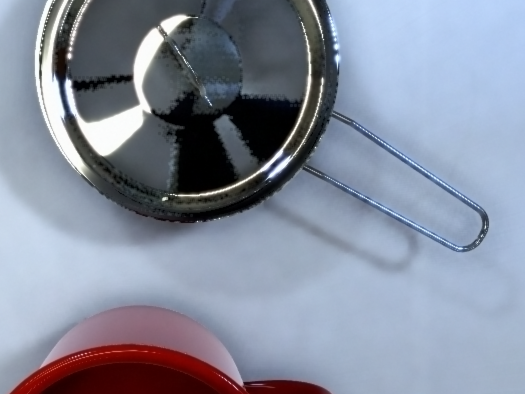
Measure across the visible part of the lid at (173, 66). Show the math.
Real size ≈ 9.9 cm
Edges: (39, 66), (339, 66)
Size in pixels = 339 − 39 = 300 px
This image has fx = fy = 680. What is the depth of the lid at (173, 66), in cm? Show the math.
Distance = focal length × real size / size in pixels = 680 × 9.9 / 300 = 22.4 cm
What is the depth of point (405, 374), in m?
0.270
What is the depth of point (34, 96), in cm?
25.1
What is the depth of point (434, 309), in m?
0.265
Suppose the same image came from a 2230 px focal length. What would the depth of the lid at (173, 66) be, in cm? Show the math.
Distance = focal length × real size / size in pixels = 2230 × 9.9 / 300 = 73.6 cm
